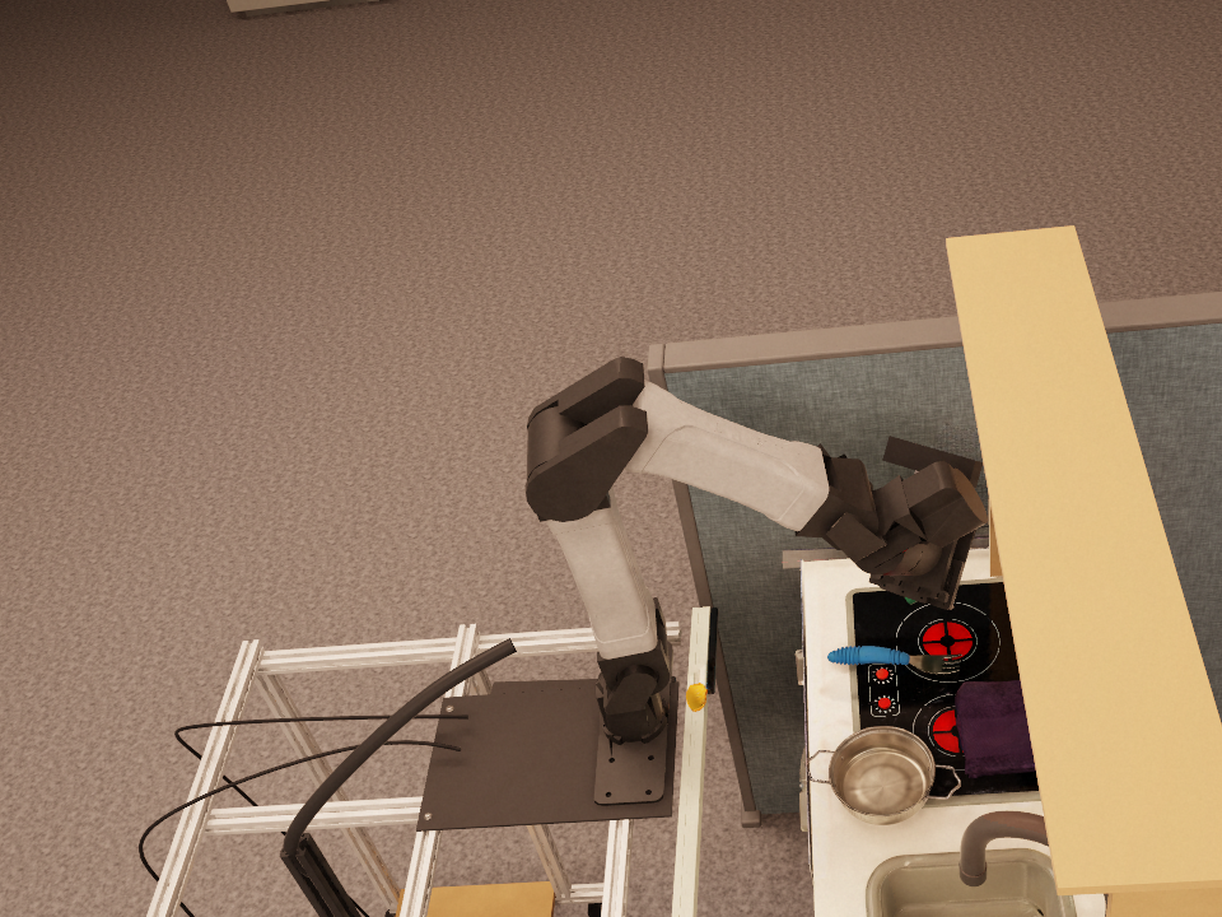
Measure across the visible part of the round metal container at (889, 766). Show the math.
Physical size ~ 9.9 cm
Opposite edges: (860, 729), (904, 820)
Size in the image = sqrt((904 - 860)**2 + (820 - 729)**2) = 101 px
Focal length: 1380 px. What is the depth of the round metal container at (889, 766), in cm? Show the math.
Depth = focal length * physical size / size in the image = 1380 * 9.9 / 101 = 135.3 cm
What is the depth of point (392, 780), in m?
2.21
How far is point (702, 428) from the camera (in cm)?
115.2
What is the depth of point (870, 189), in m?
3.27
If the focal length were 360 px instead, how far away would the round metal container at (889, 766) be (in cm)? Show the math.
Depth = focal length * physical size / size in the image = 360 * 9.9 / 101 = 35.3 cm
